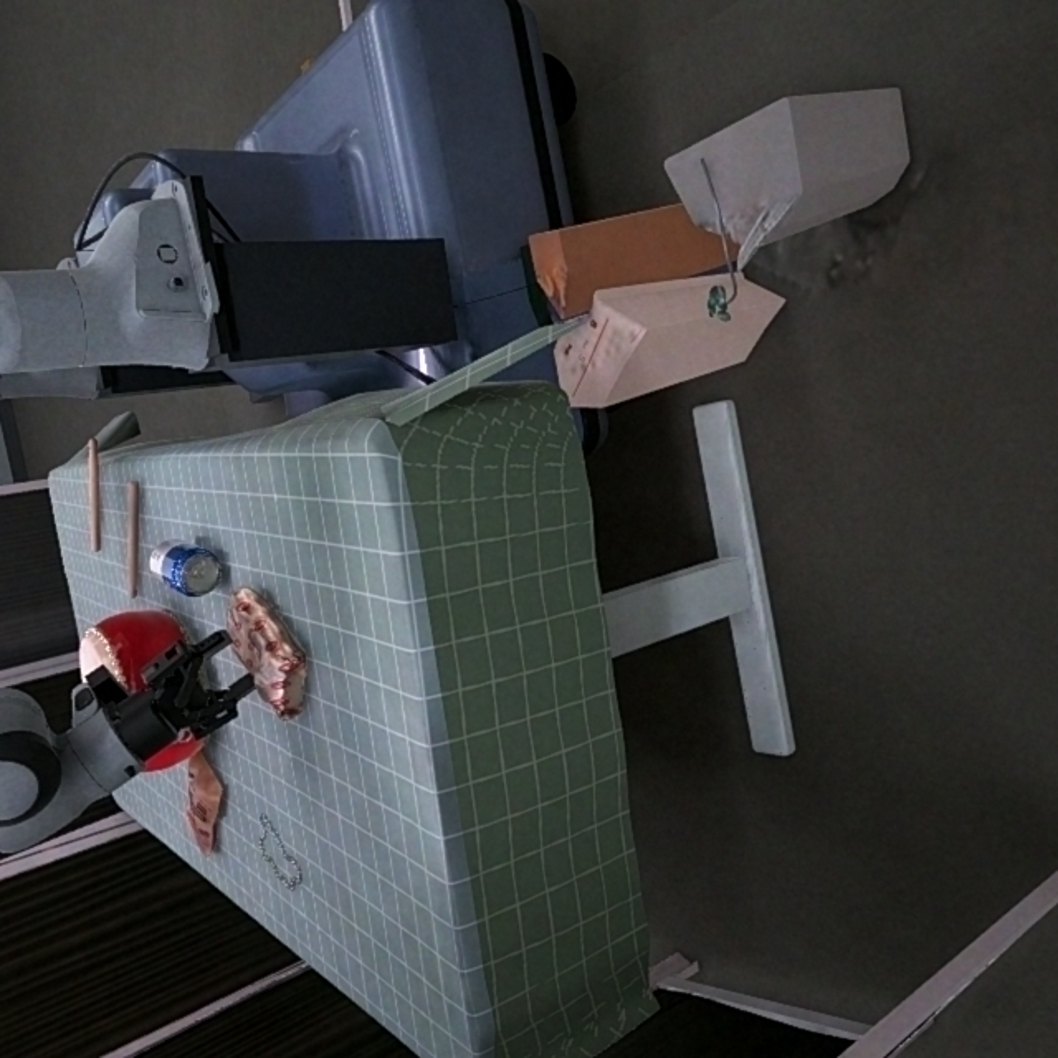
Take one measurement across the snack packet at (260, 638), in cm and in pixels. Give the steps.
True span ≈ 16.9 cm
Edge pixels: (233, 592), (303, 709)
Apparent span = √((303 - 233)² + (709 - 592)²) = 136 px
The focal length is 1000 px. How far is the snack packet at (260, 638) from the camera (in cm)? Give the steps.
Distance = focal length · true span / apparent span = 1000 · 16.9 / 136 = 124.3 cm
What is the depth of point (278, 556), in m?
1.179
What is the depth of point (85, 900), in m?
1.969
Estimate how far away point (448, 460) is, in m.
0.981
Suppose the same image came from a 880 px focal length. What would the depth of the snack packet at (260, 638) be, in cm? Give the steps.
Distance = focal length · true span / apparent span = 880 · 16.9 / 136 = 109.4 cm
